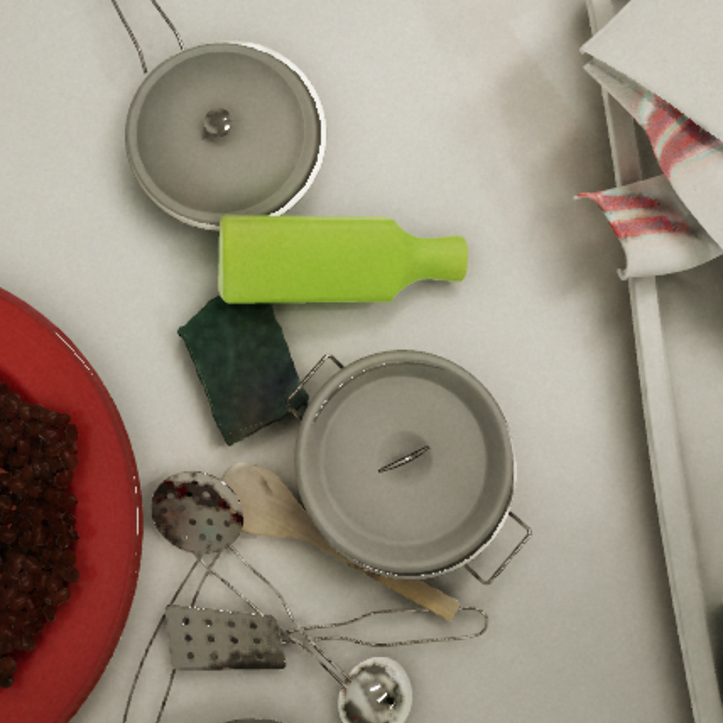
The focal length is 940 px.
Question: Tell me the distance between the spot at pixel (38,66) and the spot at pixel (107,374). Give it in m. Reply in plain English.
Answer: approx 0.168 metres

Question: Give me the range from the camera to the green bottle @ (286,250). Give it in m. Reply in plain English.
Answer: Somewhere near 0.435 metres.

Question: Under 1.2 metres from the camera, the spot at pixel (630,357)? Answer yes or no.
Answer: yes

